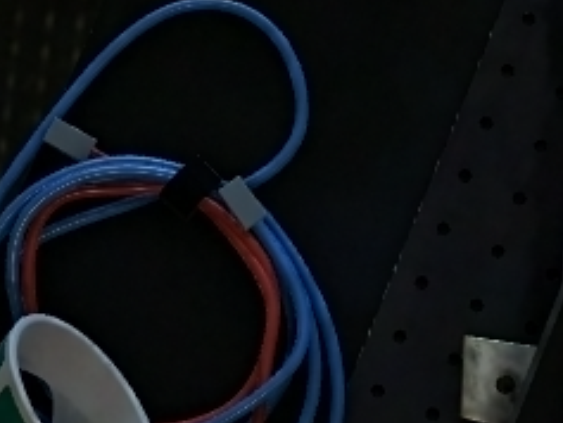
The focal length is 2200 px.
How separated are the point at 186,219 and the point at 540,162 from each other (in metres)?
0.156

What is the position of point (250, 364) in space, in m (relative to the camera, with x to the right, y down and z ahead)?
(-0.013, 0.067, 0.959)

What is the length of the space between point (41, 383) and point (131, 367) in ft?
0.132

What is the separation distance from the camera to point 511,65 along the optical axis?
0.971 meters

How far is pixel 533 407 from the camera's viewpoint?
889 millimetres

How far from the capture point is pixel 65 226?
3.114 ft

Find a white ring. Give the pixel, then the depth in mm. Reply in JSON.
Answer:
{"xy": [96, 421], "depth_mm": 930}

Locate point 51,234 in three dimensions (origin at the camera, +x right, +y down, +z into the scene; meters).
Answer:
(-0.100, 0.010, 0.949)

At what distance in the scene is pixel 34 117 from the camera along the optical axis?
1.657m

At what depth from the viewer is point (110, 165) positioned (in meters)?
0.946

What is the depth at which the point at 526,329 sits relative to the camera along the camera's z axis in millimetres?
956

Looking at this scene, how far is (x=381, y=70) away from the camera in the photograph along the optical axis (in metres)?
0.981

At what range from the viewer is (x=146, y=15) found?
0.979 meters
